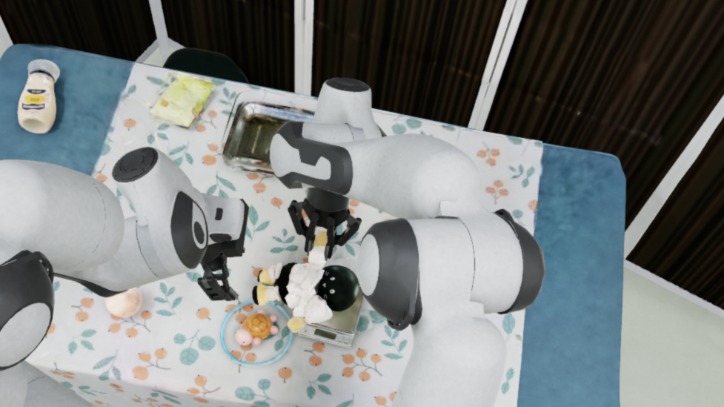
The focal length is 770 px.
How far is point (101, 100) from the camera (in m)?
1.62
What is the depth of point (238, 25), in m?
2.15
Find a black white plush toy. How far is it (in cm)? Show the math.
Position in the image: (310, 277)
Opposite edges: (288, 263), (326, 321)
Span in the image = √((326 − 288)² + (321 − 263)²) = 69 px
Physical span ≈ 12.6 cm
Distance = focal length × physical span ÷ span in the image = 770 × 12.6 ÷ 69 = 140.6 cm
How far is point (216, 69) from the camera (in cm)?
218.2
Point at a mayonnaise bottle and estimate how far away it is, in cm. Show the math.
Position in the image: (31, 110)
Opposite edges: (34, 132), (41, 59)
Span in the image = √((41 − 34)² + (132 − 59)²) = 73 px
Physical span ≈ 15.9 cm
Distance = focal length × physical span ÷ span in the image = 770 × 15.9 ÷ 73 = 167.7 cm
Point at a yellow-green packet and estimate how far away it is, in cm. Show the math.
Position in the image: (187, 93)
Opposite edges: (167, 88), (200, 112)
Span in the image = √((200 − 167)² + (112 − 88)²) = 41 px
Physical span ≈ 9.3 cm
Distance = focal length × physical span ÷ span in the image = 770 × 9.3 ÷ 41 = 174.7 cm
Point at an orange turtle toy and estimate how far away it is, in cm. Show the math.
Position in the image: (255, 327)
Opposite edges: (237, 341), (275, 316)
Span in the image = √((275 − 237)² + (341 − 316)²) = 45 px
Physical span ≈ 8.6 cm
Distance = focal length × physical span ÷ span in the image = 770 × 8.6 ÷ 45 = 147.2 cm
